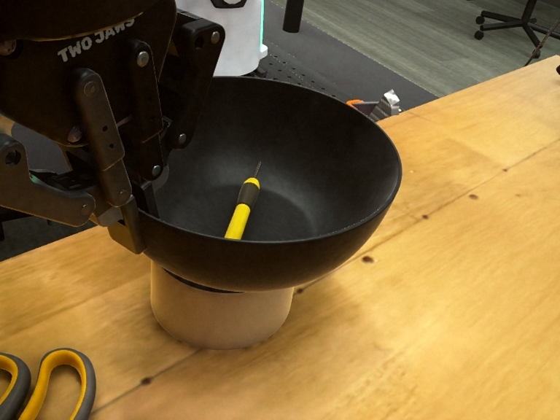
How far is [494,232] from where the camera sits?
0.511 metres

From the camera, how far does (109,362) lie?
0.345 metres

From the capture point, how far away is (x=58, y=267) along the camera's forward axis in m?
0.404

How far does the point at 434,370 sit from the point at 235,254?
0.179 metres

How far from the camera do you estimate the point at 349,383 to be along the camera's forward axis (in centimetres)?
35.6

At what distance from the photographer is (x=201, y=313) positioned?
0.346 m

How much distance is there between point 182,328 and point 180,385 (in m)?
0.035

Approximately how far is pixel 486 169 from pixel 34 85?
0.500m

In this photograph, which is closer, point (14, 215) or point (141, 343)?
point (141, 343)

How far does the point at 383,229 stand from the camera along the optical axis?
492 mm

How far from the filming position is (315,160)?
39.9cm

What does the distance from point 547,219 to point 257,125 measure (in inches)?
11.74

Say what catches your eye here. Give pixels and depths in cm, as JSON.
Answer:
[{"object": "small yellow screwdriver", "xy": [250, 196], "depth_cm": 36.8}, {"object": "scissors", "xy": [45, 364], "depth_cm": 32.4}]

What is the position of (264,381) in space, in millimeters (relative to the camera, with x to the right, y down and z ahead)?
(-9, 101, 349)

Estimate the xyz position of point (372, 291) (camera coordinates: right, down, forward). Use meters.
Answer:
(0.067, 0.059, 0.427)

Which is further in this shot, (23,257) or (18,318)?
(23,257)

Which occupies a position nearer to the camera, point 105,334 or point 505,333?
point 105,334

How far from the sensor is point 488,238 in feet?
1.646
